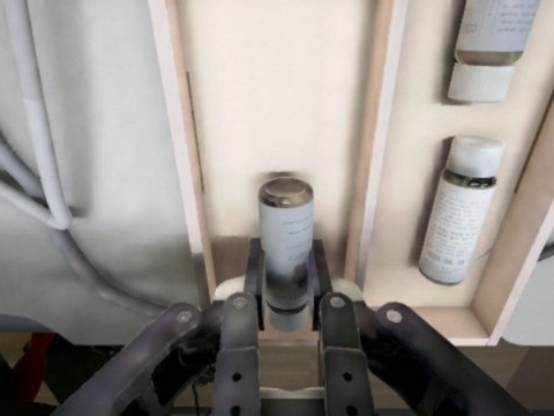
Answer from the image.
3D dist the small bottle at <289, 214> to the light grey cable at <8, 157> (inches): 6
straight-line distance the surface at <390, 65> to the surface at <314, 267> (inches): 3
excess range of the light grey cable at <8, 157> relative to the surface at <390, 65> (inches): 2
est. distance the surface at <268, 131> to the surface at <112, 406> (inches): 5
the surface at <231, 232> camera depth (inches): 7
